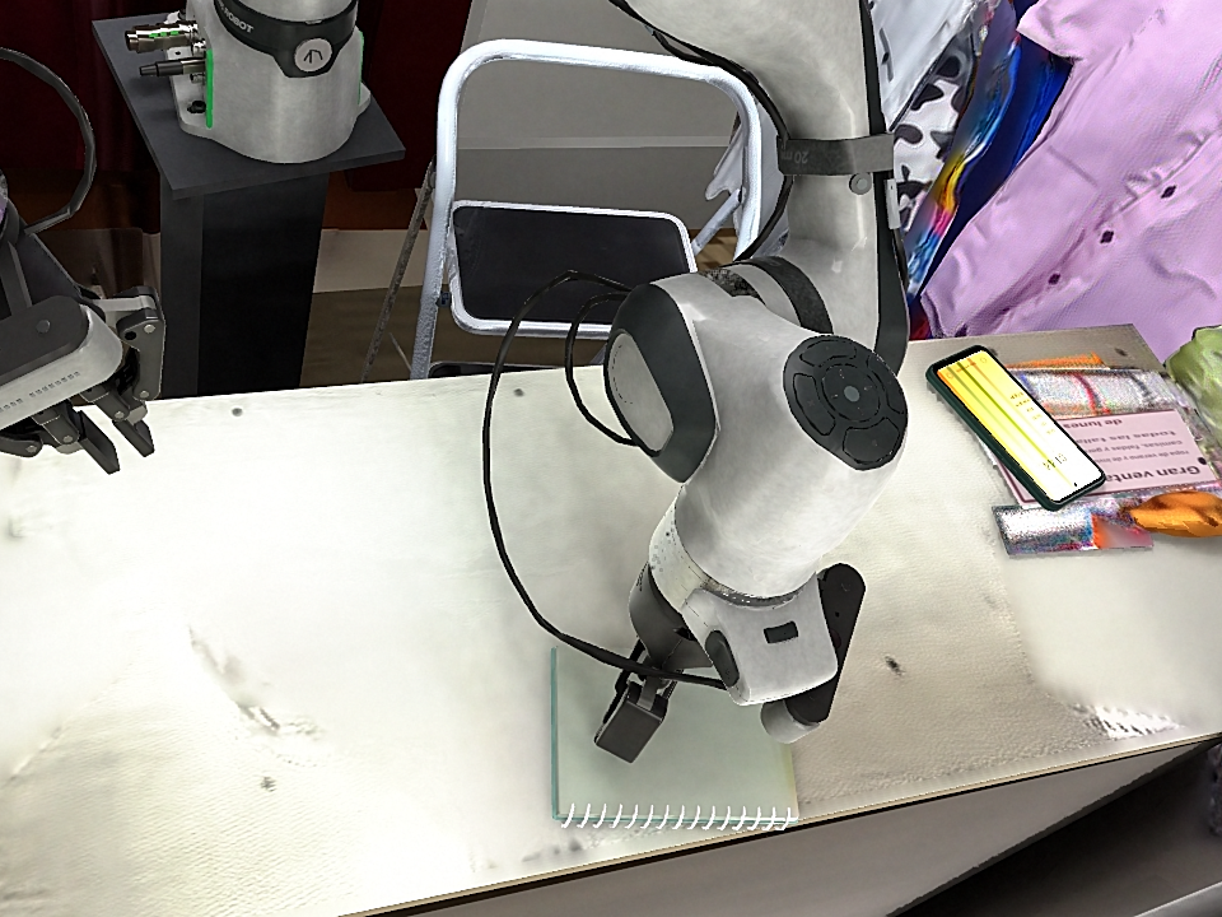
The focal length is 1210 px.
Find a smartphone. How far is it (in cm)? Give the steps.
Position in the image: (1030, 454)
Endpoints: (947, 356), (1081, 497)
Span in pixels = √((1081 - 947)² + (497 - 356)²) = 195 px
Physical span ≈ 17.1 cm
Depth = focal length · physical span / span in pixels = 1210 · 17.1 / 195 = 106.1 cm
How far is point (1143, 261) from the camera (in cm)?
137.5
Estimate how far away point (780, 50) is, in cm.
61.5
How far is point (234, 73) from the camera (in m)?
1.045
